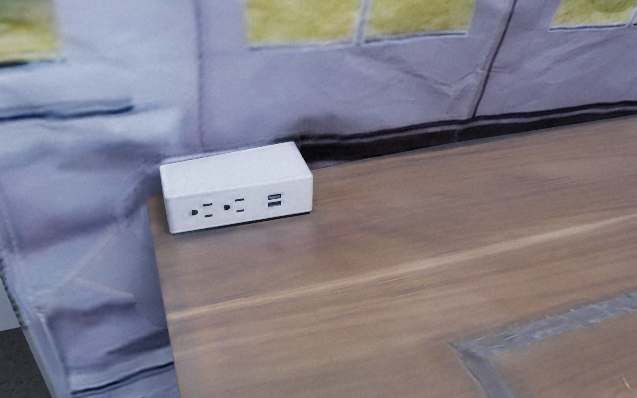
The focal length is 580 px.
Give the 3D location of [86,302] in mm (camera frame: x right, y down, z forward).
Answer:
(-250, 112, 628)

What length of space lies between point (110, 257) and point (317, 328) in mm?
259

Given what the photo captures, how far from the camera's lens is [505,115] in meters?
0.708

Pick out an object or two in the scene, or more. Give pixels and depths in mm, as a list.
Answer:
- white box (255, 178): 552 mm

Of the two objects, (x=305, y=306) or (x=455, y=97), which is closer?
(x=305, y=306)

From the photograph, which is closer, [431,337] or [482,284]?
[431,337]

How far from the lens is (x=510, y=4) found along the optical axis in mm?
595

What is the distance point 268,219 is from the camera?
575 mm

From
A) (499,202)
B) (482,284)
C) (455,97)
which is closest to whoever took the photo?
(482,284)

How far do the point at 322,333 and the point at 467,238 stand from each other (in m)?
0.188

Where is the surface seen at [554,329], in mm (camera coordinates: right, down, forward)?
(194, 107, 477)

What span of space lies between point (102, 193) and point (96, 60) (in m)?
0.136

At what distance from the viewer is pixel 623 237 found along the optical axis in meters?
0.578

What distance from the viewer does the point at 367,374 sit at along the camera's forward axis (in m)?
0.435

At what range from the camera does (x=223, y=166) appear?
0.567m

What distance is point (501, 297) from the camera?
0.505m

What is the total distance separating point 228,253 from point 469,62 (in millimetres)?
330

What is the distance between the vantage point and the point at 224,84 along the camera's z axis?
539 mm
